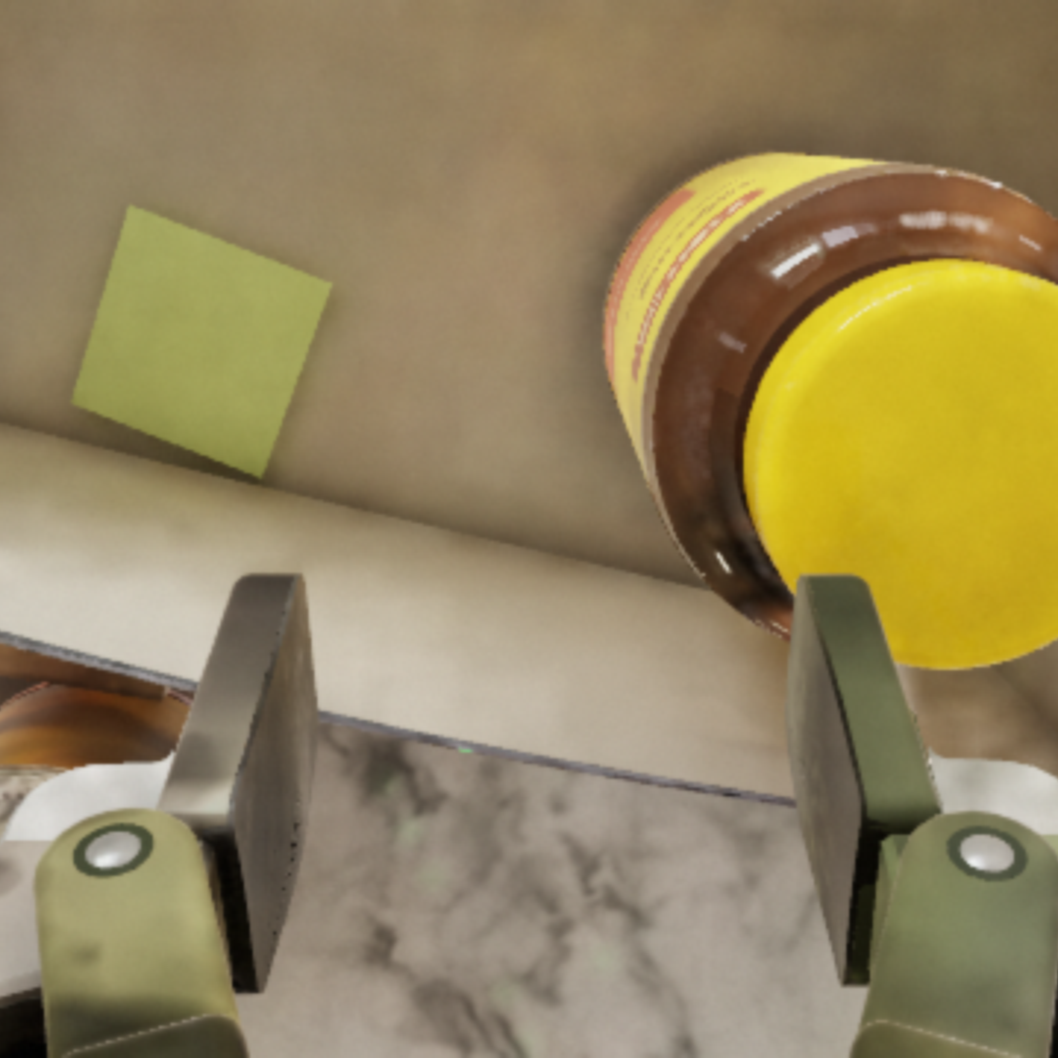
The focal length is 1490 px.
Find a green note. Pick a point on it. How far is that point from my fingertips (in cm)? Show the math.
Where the fingertips would meet: pixel (556, 635), depth ≈ 15.7 cm
Green note: pixel (171, 336), depth ≈ 35.1 cm
Ahead = object depth - fingertip depth = 35.1 - 15.7 = 19.4 cm
Right of the fingertips ≈ -9.2 cm
Down from the fingertips ≈ -5.7 cm
Total distance = sqrt(ahead^2 + right^2 + down^2) = sqrt(19.4^2 + (-9.2)^2 + (-5.7)^2) = 22.2 cm
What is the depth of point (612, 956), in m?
0.401
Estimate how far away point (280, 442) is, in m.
0.361
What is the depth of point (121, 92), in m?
0.340
